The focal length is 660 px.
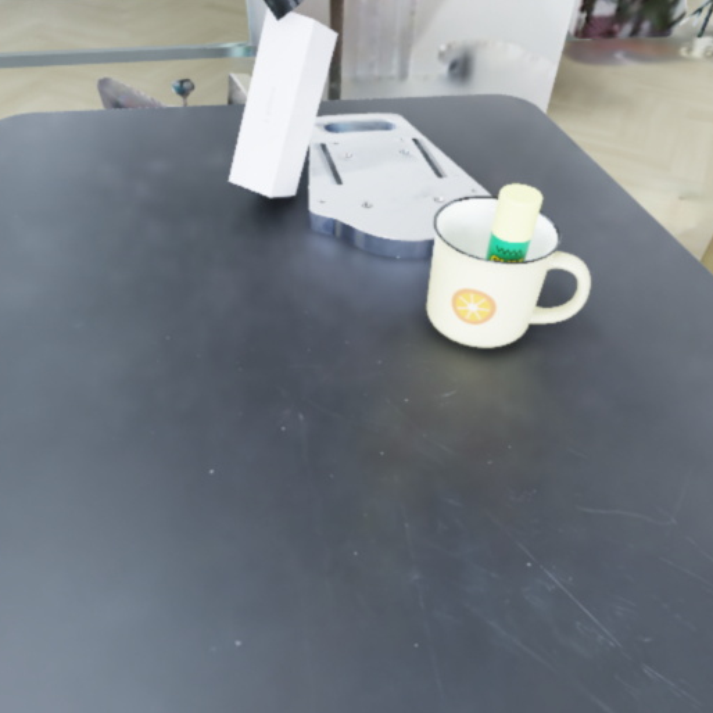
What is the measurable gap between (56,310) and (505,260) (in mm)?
360

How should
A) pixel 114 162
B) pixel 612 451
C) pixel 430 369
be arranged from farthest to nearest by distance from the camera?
pixel 114 162 > pixel 430 369 > pixel 612 451

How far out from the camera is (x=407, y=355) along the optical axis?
0.526 metres

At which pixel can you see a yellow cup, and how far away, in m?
[469, 311], 0.509 m

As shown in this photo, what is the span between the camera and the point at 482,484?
1.414 ft

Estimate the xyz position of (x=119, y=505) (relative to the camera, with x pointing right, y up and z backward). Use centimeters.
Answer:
(-14.7, -9.3, -40.4)

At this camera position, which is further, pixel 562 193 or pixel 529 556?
pixel 562 193

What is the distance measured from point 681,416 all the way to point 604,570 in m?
0.162

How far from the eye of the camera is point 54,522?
392mm

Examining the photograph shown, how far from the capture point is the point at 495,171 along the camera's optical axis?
777 millimetres

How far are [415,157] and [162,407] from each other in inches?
16.76

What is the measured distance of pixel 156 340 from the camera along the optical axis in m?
0.524

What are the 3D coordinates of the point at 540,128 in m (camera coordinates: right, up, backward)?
(0.235, 0.288, -0.875)

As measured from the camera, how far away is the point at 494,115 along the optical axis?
0.898 m

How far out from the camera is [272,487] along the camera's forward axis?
1.380 feet

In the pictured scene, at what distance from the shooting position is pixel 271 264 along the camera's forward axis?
2.009 ft

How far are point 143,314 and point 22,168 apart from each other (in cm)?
29.9
